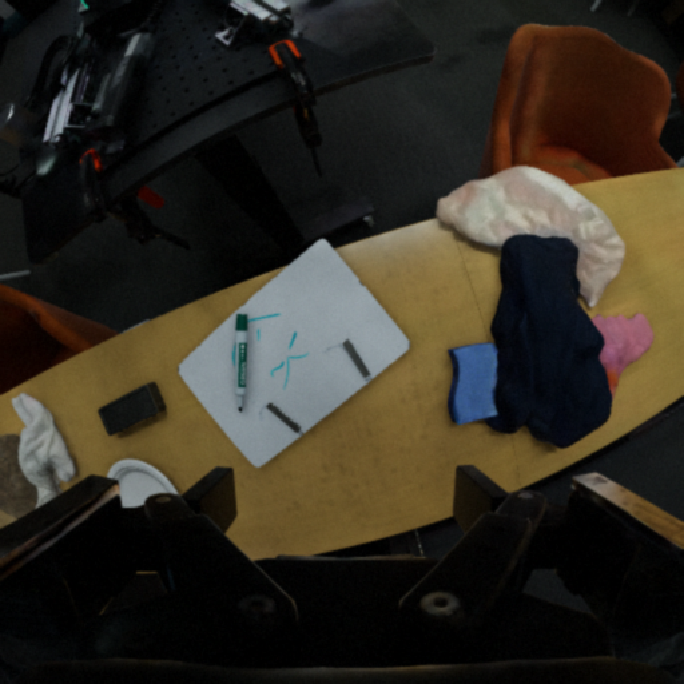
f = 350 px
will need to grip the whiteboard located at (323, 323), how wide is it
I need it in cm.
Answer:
19.9 centimetres
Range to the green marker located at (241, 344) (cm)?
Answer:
48.0 centimetres
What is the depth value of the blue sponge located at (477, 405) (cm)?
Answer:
47.4 centimetres
